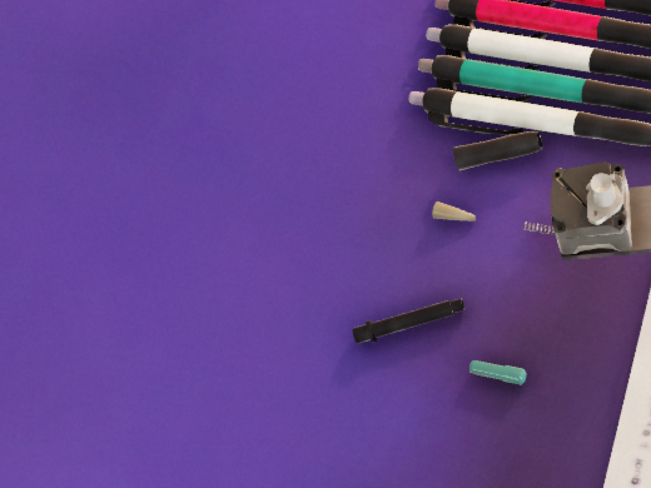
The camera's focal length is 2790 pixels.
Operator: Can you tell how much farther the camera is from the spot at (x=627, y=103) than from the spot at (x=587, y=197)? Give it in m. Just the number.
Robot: 0.3
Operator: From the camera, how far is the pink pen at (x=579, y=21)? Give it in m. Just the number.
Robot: 1.3
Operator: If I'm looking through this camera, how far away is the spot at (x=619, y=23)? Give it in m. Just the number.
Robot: 1.3
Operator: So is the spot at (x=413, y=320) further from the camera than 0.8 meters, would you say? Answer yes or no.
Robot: yes
